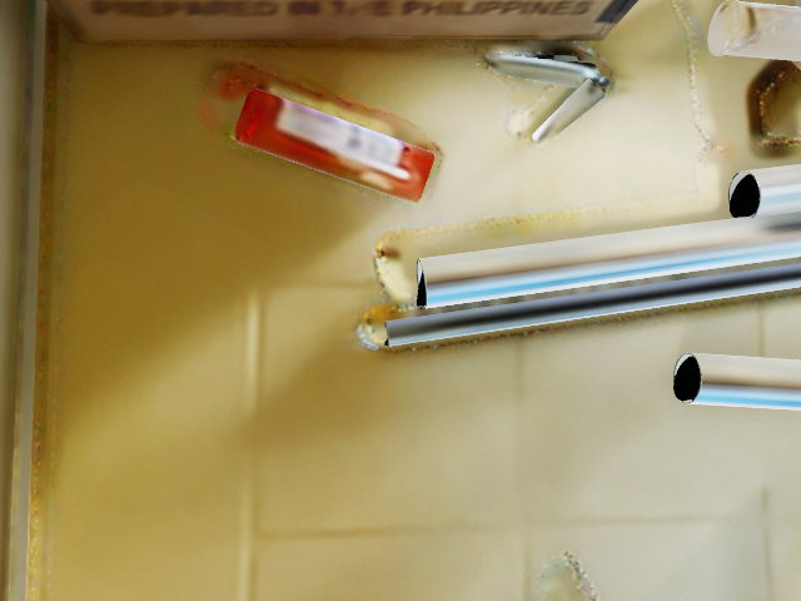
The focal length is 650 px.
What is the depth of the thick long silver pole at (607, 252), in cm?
26.5
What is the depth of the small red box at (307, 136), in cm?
25.6
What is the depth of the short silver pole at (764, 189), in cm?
26.8
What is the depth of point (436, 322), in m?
0.258
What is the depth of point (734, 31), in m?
0.267
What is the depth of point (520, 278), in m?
0.252
